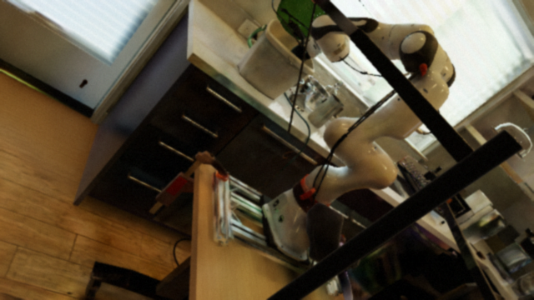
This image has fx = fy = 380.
- How far into the scene is the drawer at 198,133, counting from the camera? Answer in meters.
- Roughly 1.55 m
- Need the drawer at 198,133's length. Answer in meters.
- Roughly 0.31 m
